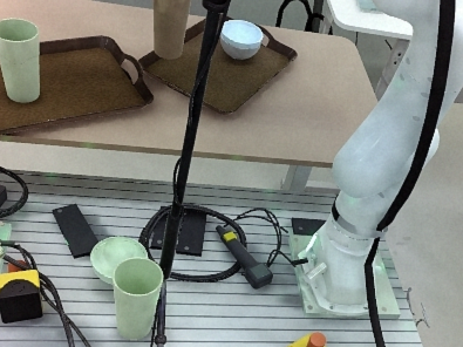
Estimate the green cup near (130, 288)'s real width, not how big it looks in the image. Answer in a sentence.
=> That'd be about 7 cm.
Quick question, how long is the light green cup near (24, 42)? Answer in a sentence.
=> I'd say 17 cm.
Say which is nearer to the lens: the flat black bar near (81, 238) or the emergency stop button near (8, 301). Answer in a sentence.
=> Pretty sure it's the emergency stop button.
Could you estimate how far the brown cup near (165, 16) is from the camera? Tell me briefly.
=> 125 cm, roughly.
